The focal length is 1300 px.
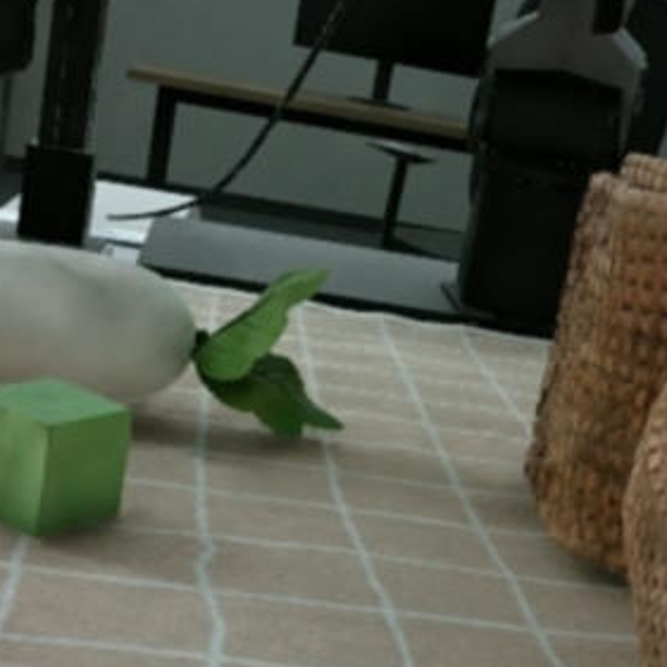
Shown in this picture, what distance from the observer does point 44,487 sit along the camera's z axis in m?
0.359

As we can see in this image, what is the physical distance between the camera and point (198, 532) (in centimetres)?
39.0

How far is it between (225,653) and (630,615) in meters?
0.135

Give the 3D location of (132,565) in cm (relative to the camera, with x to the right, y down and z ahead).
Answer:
(-5.6, 6.5, 35.8)

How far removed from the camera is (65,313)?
1.510 feet

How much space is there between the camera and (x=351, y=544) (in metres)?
0.402

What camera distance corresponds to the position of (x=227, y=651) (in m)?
0.316

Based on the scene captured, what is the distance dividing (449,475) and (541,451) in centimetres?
4.2

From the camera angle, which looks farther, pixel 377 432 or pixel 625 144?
pixel 625 144

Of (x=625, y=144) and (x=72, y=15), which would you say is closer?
(x=625, y=144)

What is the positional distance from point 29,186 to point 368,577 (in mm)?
535

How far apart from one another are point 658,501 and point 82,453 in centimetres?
16.8

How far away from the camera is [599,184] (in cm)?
44.9

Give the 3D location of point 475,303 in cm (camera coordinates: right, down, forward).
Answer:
(8.8, -1.8, 80.5)

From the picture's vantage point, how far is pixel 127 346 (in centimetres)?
46.3

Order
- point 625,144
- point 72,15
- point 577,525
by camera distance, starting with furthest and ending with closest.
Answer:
point 72,15
point 625,144
point 577,525

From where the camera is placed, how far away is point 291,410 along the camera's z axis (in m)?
0.486
